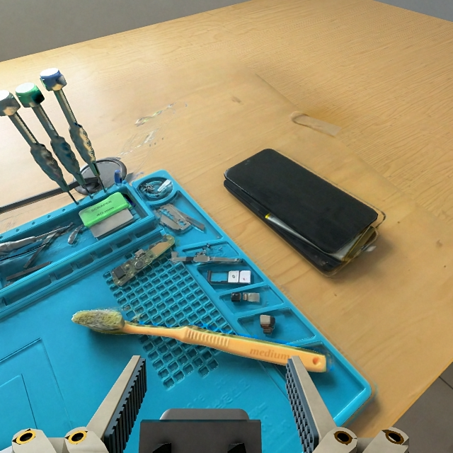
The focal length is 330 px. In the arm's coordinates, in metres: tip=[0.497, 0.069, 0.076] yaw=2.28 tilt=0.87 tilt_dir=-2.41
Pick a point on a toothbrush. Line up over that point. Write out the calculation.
Toothbrush: at (315, 359)
Spot straight below the gripper: (220, 385)
Error right in the picture ~ 0.068 m
Error up in the picture ~ 0.014 m
Picture right, in the arm's axes = (cos(yaw), sin(yaw)) = (cos(2.28), sin(2.28)) = (-0.651, 0.759)
Picture up, in the arm's axes = (-sin(yaw), cos(yaw)) = (-0.759, -0.651)
Move = error right * picture right + error up * picture up = 0.068 * (-0.651, 0.759) + 0.014 * (-0.759, -0.651) = (-0.055, 0.042) m
Goal = tip + move = (0.497, 0.069) + (-0.055, 0.042) = (0.442, 0.111) m
Length of the move = sqrt((-0.055)**2 + 0.042**2) = 0.069 m
Lined up before moving (within 0.02 m)? 0.069 >= 0.02, so no
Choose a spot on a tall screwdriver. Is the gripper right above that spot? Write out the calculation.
Tall screwdriver: at (29, 96)
Spot straight below the gripper: (220, 385)
Error right in the picture ~ -0.138 m
Error up in the picture ~ 0.165 m
Picture right, in the arm's axes = (cos(yaw), sin(yaw)) = (cos(2.28), sin(2.28)) = (-0.651, 0.759)
Picture up, in the arm's axes = (-sin(yaw), cos(yaw)) = (-0.759, -0.651)
Move = error right * picture right + error up * picture up = -0.138 * (-0.651, 0.759) + 0.165 * (-0.759, -0.651) = (-0.035, -0.212) m
Goal = tip + move = (0.497, 0.069) + (-0.035, -0.212) = (0.462, -0.143) m
Length of the move = sqrt((-0.035)**2 + (-0.212)**2) = 0.215 m
Lined up (within 0.02 m)? 0.215 >= 0.02, so no
